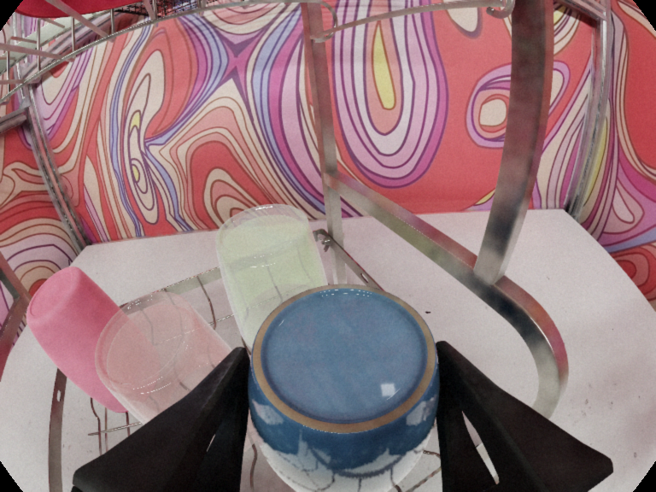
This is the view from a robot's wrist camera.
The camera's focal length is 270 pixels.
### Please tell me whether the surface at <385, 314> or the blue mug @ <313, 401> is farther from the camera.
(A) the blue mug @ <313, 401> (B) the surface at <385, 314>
B

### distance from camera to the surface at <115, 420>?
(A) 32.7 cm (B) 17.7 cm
B

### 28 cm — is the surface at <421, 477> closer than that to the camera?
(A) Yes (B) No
A

